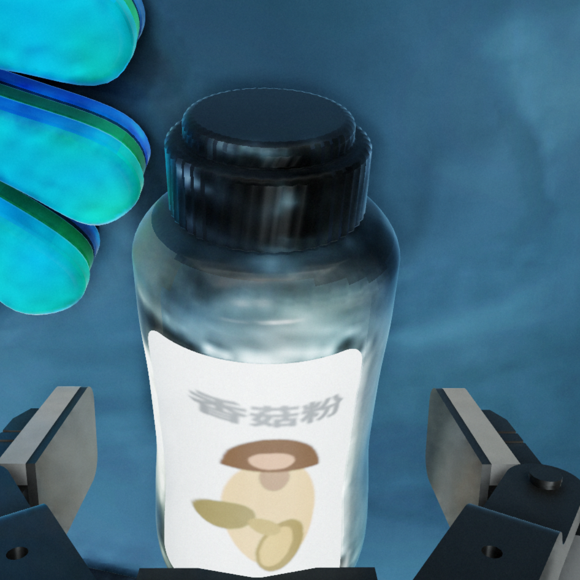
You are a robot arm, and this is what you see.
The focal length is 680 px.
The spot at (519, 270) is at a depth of 0.193 metres.
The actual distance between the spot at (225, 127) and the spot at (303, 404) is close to 0.057 metres.
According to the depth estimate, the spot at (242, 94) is 0.143 metres from the camera.
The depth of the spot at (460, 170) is 0.175 metres.
